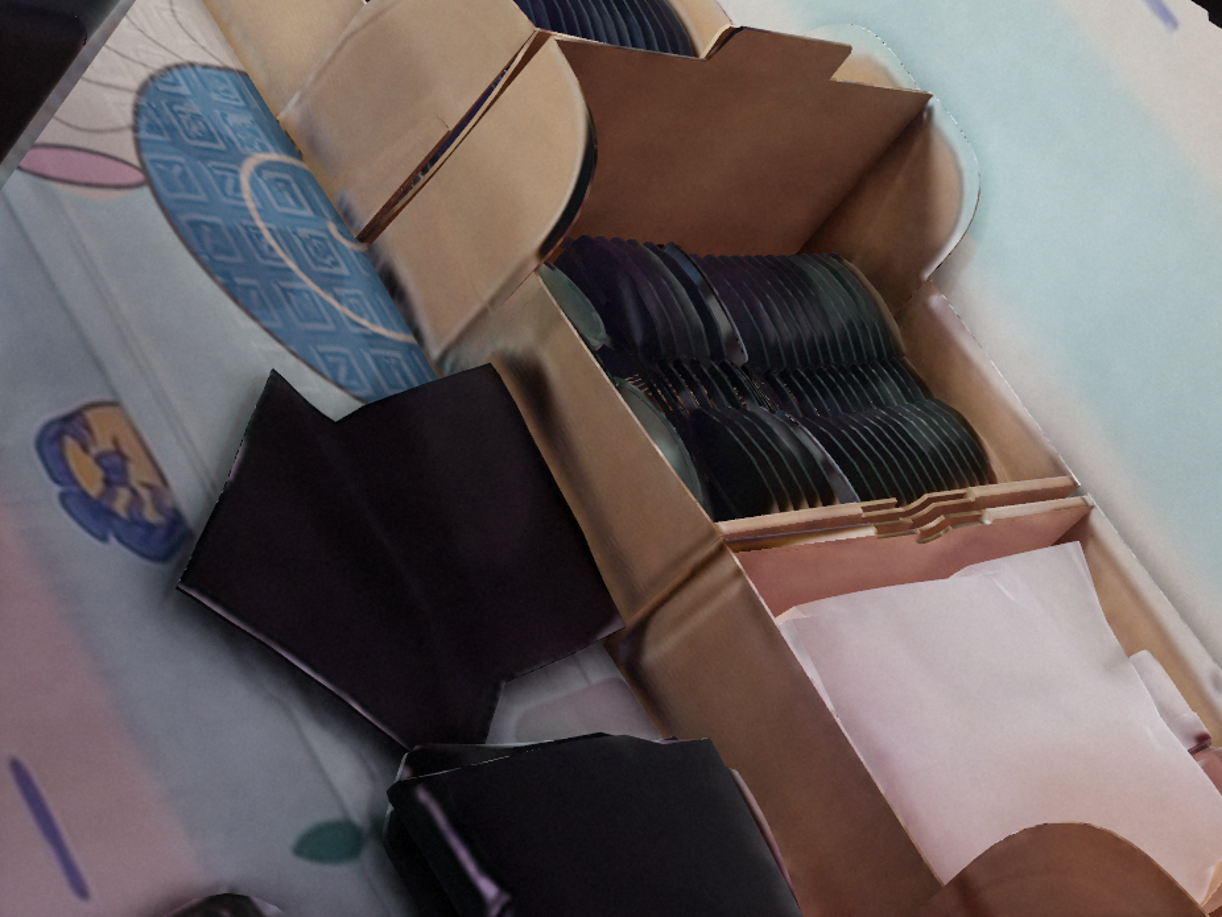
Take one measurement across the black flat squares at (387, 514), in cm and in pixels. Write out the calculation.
Actual span ~ 12.0 cm
Opposite edges: (250, 417), (578, 650)
Apparent span = sqrt((578 - 250)**2 + (650 - 417)**2) = 402 px
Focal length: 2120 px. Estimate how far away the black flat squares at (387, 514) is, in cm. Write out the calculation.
Depth = focal length * actual span / apparent span = 2120 * 12.0 / 402 = 63.3 cm
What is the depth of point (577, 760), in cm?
55.3
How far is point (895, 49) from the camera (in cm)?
90.0
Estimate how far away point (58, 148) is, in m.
0.642
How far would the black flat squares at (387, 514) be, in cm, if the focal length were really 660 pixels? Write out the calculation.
Depth = focal length * actual span / apparent span = 660 * 12.0 / 402 = 19.7 cm
